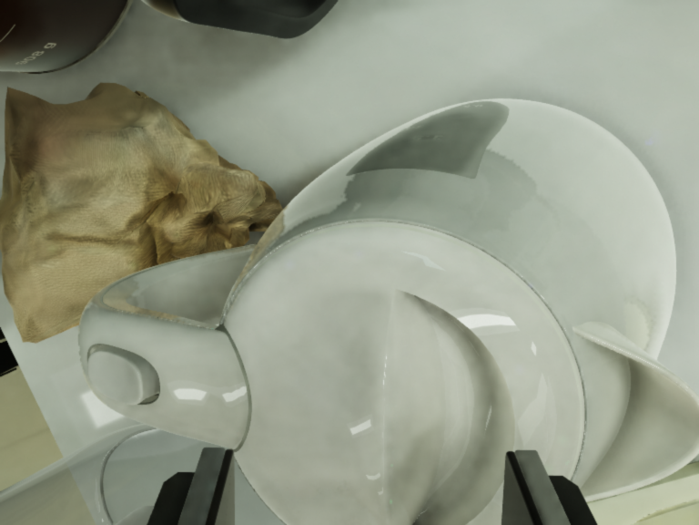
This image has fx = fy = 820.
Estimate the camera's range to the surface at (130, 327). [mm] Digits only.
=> 249
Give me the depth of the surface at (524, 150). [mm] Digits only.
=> 266
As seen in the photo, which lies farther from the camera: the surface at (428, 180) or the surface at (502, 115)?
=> surface at (502, 115)
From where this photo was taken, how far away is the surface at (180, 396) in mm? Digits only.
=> 240
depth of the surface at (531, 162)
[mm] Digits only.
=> 258
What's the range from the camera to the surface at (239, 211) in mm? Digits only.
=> 412
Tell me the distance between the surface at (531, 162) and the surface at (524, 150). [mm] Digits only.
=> 10
